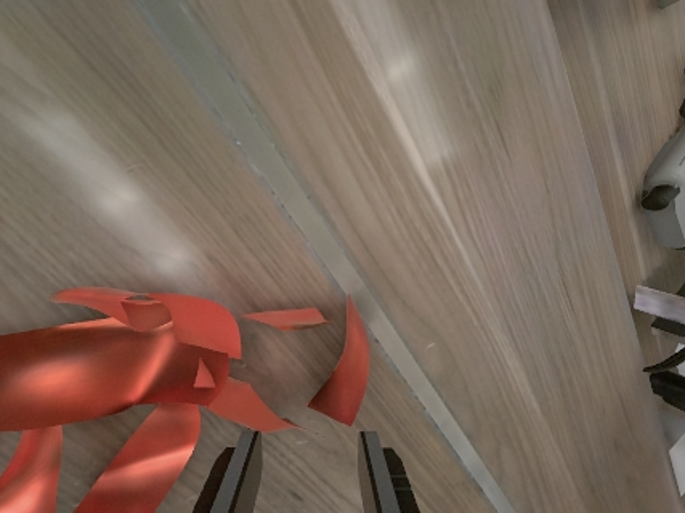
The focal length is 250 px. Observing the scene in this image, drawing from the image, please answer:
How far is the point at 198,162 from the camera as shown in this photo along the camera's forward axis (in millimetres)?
144

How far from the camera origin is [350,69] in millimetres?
171

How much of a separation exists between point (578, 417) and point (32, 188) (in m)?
0.542

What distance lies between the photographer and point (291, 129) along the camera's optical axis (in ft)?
0.530

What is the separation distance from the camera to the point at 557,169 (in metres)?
0.257

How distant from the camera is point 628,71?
333 mm

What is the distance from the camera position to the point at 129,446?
14.8cm

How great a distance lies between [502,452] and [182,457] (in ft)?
1.039

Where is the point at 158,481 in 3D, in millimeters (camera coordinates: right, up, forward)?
(-122, -146, 151)

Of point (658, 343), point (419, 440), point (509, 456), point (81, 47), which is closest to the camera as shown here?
point (81, 47)

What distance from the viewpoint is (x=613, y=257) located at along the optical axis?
310 mm

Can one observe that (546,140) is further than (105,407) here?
Yes

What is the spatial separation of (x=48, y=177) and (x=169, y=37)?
0.327 feet

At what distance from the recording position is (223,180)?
0.150 meters

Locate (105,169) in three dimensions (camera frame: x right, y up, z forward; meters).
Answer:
(-0.133, 0.048, 0.127)

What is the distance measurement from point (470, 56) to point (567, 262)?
220mm

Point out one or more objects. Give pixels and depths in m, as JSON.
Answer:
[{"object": "game controller", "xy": [677, 217], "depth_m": 0.365}, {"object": "red ribbon", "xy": [177, 329], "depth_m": 0.139}]

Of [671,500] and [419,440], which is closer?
[419,440]
